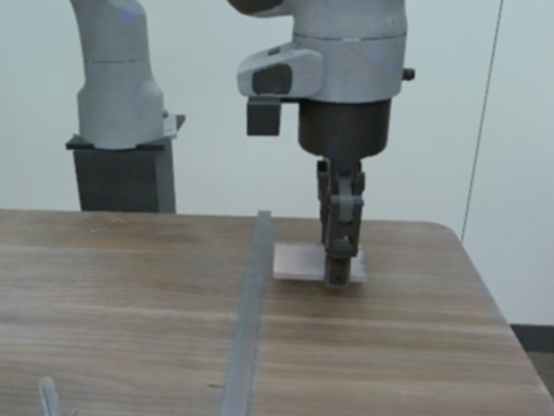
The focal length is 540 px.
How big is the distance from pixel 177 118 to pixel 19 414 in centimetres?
76.3

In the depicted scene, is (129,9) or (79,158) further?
(79,158)

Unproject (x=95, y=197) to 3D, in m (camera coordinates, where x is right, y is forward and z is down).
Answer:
(-0.316, 0.925, -0.018)

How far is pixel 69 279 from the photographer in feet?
1.704

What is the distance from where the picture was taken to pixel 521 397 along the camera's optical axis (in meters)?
0.395

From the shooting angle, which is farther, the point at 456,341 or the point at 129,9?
the point at 129,9

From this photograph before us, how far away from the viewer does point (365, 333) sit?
1.496 feet

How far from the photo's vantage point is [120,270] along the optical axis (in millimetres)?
537

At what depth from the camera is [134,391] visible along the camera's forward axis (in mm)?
385

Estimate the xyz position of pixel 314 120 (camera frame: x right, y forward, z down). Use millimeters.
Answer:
(29, 433, -69)

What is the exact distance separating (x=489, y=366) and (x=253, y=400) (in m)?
0.181

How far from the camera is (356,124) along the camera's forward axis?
1.392 ft

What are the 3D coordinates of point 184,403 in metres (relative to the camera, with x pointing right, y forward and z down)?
(-0.064, 0.376, 0.136)

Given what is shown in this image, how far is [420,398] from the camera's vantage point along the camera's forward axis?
39.0cm

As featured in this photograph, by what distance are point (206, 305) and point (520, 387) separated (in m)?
0.254

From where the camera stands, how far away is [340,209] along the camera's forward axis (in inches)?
16.63

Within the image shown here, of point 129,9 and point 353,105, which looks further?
point 129,9

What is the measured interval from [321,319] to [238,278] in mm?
99

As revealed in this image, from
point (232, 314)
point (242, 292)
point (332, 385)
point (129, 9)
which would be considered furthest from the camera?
point (129, 9)

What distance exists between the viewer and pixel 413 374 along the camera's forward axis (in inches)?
16.24

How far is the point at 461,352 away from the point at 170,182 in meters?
0.704

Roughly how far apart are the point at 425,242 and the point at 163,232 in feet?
0.962

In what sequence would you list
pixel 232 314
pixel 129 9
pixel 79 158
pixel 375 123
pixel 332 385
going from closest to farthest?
pixel 332 385 < pixel 375 123 < pixel 232 314 < pixel 129 9 < pixel 79 158
